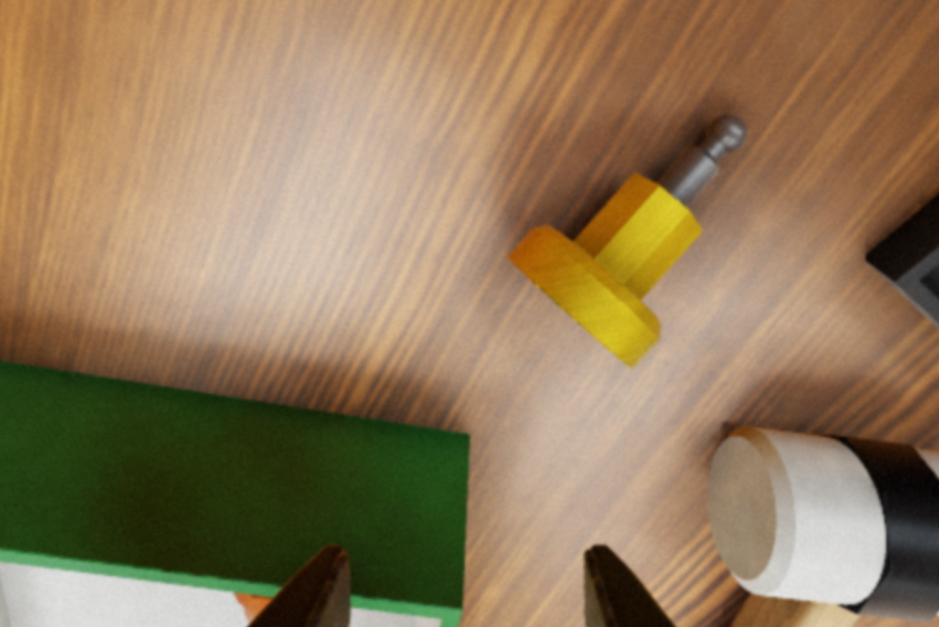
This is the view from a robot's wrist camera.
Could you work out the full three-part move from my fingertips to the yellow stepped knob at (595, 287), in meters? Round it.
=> right: 0.03m; up: 0.04m; forward: 0.03m
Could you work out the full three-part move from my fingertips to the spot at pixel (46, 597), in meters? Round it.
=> left: 0.15m; down: 0.09m; forward: 0.08m
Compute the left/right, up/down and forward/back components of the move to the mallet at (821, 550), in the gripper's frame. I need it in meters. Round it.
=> right: 0.08m; down: 0.03m; forward: 0.03m
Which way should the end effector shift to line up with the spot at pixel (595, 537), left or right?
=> right
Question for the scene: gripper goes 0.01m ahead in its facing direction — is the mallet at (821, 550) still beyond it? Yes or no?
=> yes
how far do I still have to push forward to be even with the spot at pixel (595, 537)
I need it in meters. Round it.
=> 0.08m
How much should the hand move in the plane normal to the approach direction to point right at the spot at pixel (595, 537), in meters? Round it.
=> right: 0.04m; down: 0.07m
